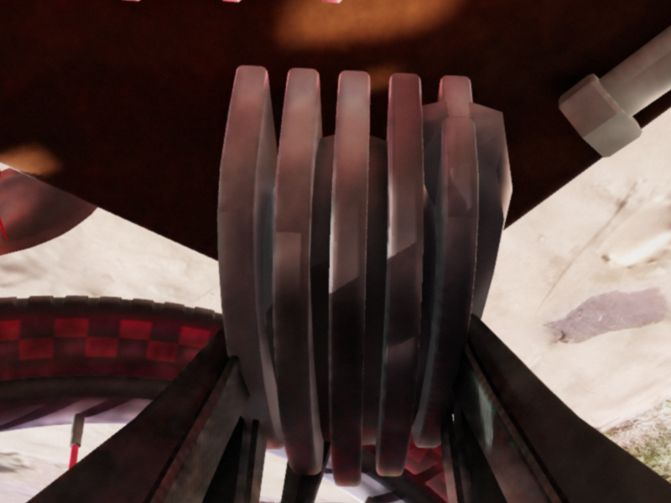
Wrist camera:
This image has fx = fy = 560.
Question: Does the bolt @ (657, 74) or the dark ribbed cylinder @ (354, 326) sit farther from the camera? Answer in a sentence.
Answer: Given the bolt @ (657, 74) and the dark ribbed cylinder @ (354, 326), the farther one from the lens is the bolt.

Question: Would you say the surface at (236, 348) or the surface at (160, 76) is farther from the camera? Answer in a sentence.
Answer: As for the surface at (236, 348) and the surface at (160, 76), the farther away is the surface at (160, 76).

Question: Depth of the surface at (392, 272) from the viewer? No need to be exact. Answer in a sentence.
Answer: The depth at the surface at (392, 272) is 3 in.

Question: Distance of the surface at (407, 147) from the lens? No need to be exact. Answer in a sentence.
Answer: The surface at (407, 147) is at a depth of 3 in.

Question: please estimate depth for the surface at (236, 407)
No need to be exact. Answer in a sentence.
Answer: The distance from the camera to the surface at (236, 407) comes out to 3 in.

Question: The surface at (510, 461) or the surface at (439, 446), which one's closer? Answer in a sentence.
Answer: Comparing the surface at (439, 446) and the surface at (510, 461), the smaller distance from the camera belongs to the surface at (510, 461).

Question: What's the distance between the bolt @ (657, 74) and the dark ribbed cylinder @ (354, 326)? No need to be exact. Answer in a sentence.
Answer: The Euclidean distance from the bolt @ (657, 74) to the dark ribbed cylinder @ (354, 326) measures 3 in.

